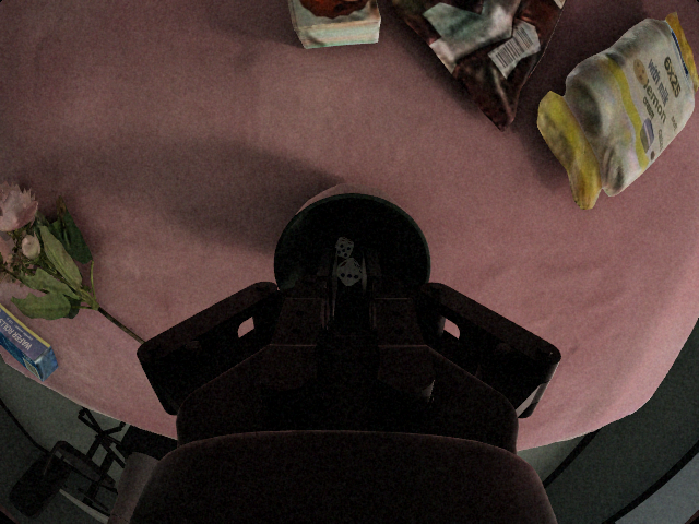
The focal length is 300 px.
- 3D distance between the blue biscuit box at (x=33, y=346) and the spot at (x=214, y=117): 0.446 m
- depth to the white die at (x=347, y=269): 0.153 m
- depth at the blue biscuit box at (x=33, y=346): 0.252 m
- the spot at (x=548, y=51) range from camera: 0.147 m
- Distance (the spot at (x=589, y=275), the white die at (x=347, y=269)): 0.238 m
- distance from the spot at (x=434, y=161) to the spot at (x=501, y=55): 0.088 m
